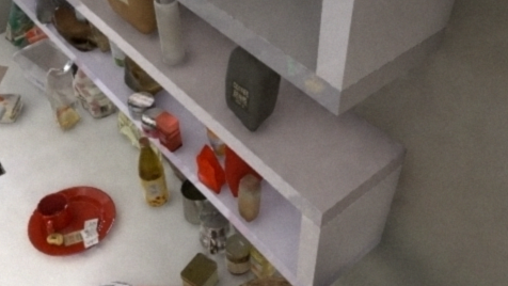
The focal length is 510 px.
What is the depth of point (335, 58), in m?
0.555
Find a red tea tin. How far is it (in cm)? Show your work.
Position in the image: (168, 121)
Opposite edges: (164, 112), (173, 152)
Apparent span = √((173 - 164)² + (152 - 112)²) = 41 px
Real span ≈ 9.3 cm
Distance = focal length · real span / apparent span = 510 · 9.3 / 41 = 115.7 cm
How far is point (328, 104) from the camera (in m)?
0.605
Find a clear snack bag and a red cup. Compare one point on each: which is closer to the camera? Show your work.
Clear snack bag: at (67, 120), depth ≈ 184.3 cm
Red cup: at (50, 204), depth ≈ 158.2 cm
Depths: 158.2 < 184.3
Answer: red cup
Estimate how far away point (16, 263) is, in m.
1.487
